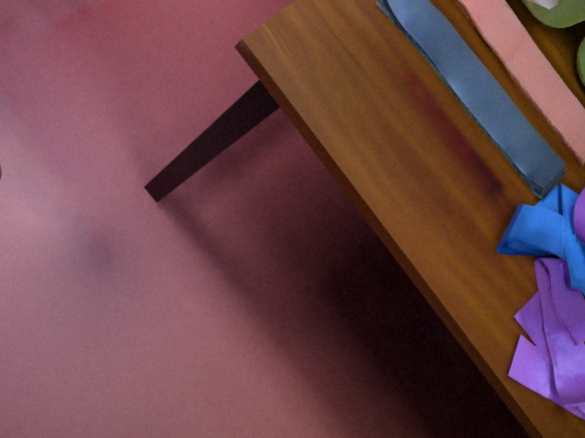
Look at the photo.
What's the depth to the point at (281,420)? 150.6 centimeters
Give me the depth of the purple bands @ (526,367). 86.5 centimeters
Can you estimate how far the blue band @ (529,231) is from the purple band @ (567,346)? 14.2 centimeters
